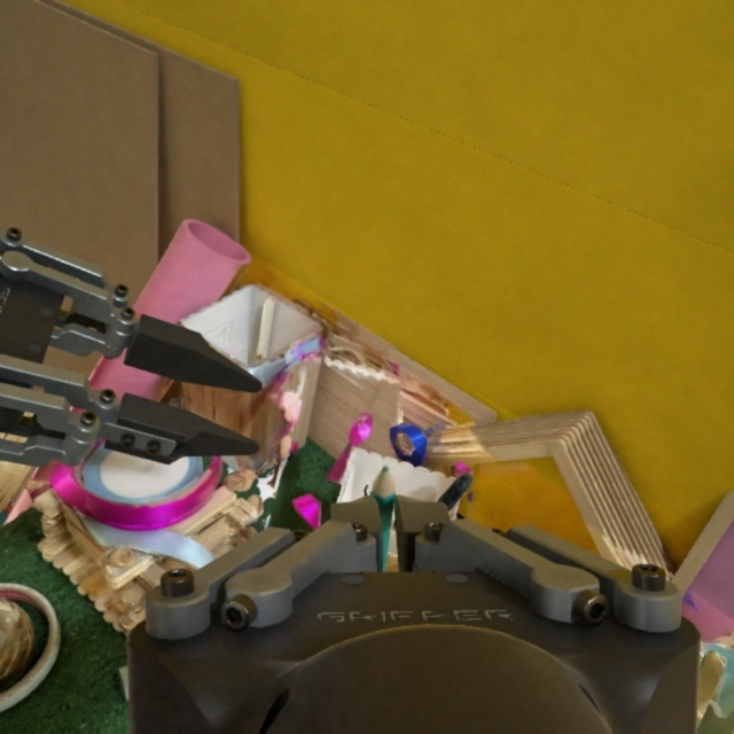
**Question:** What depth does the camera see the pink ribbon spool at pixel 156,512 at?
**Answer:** about 47.6 centimeters

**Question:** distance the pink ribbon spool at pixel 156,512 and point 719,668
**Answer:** about 34.8 centimeters

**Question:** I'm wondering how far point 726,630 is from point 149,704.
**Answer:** about 42.7 centimeters

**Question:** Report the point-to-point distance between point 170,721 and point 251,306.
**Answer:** about 53.5 centimeters

